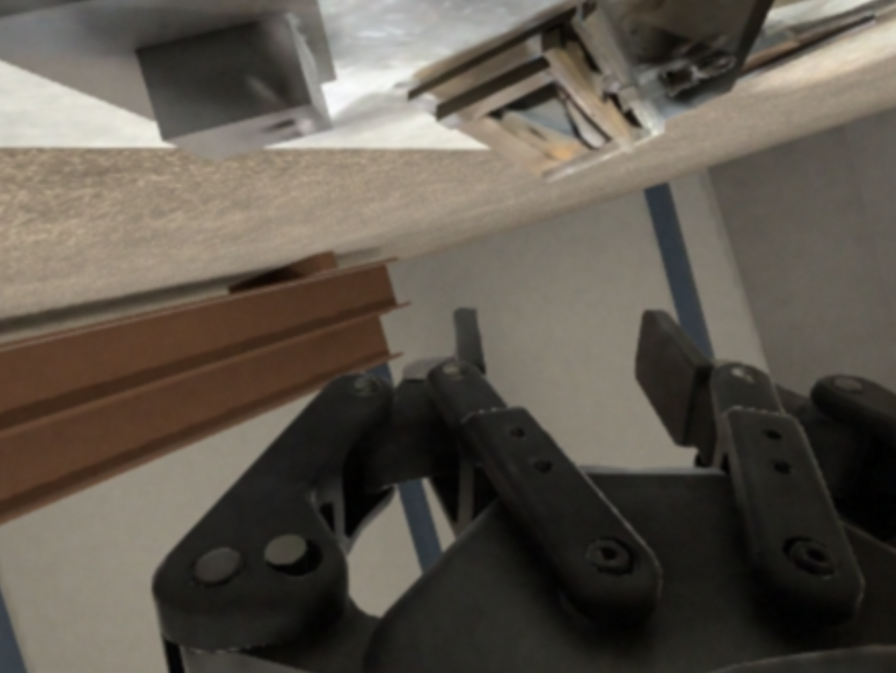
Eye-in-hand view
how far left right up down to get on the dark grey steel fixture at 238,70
17.8cm left; 7.0cm up
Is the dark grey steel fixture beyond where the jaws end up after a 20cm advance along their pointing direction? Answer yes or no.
yes
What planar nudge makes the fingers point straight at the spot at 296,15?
14.0cm left; 10.7cm up
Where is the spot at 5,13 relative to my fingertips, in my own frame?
28.3cm left; 10.1cm up; 22.3cm forward
